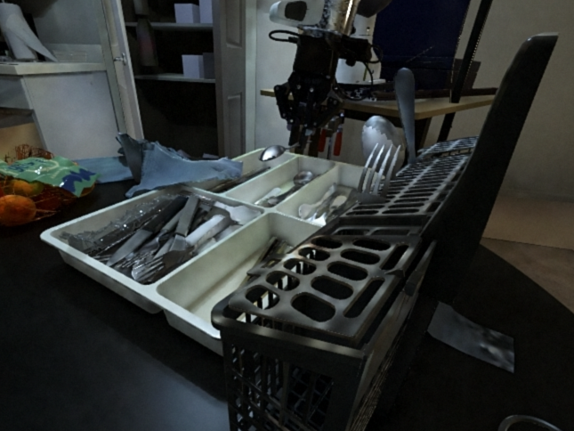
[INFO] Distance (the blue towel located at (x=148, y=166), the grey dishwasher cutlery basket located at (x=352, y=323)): 51.1 cm.
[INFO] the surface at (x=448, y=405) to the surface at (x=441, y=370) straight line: 3.4 cm.
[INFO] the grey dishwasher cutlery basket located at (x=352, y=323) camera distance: 10.6 cm.
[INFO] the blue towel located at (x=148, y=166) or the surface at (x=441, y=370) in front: The surface at (x=441, y=370).
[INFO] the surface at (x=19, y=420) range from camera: 19.3 cm.
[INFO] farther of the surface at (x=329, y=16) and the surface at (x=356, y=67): The surface at (x=356, y=67).
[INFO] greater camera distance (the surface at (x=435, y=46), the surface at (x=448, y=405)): The surface at (x=435, y=46).
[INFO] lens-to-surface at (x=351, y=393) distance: 10.0 cm.
